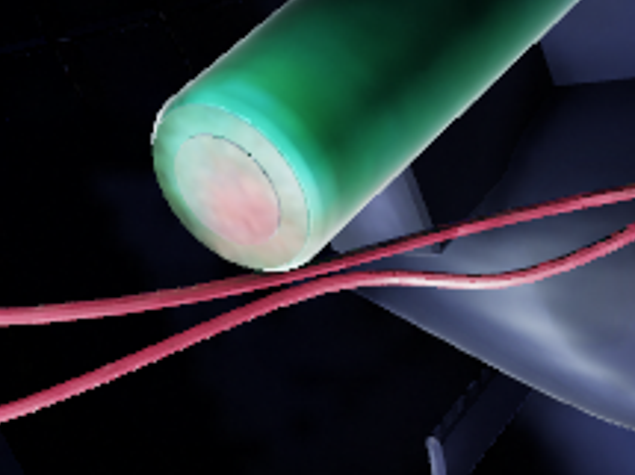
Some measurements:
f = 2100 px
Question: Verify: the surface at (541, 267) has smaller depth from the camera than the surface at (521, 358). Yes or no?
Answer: yes

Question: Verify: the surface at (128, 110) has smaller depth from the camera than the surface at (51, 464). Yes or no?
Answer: yes

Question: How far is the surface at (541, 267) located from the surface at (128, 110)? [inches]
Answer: 4.9 in

